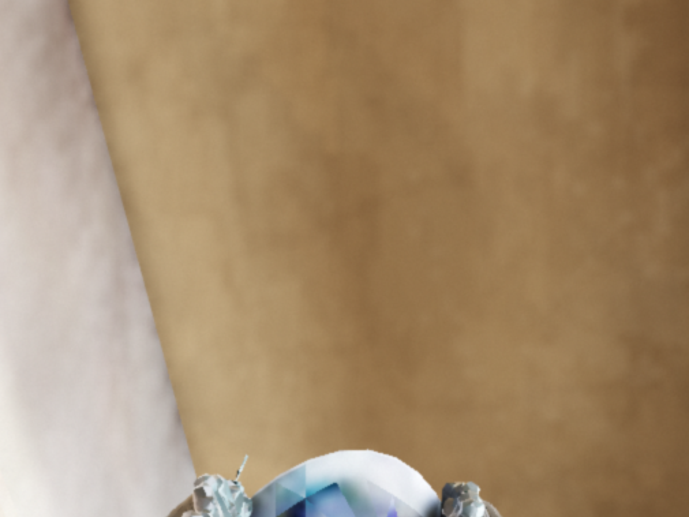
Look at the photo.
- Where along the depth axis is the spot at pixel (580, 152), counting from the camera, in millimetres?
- The camera is 351 millimetres from the spot at pixel (580, 152).
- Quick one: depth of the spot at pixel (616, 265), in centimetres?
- The depth is 37.3 centimetres.
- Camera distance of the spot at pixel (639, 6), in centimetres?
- 32.5 centimetres, roughly.
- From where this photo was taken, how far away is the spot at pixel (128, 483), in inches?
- I'd say 13.4 inches.
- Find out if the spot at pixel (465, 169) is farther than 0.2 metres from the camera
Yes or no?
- Yes.
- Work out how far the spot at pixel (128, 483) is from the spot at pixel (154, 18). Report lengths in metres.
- They're about 0.156 metres apart.
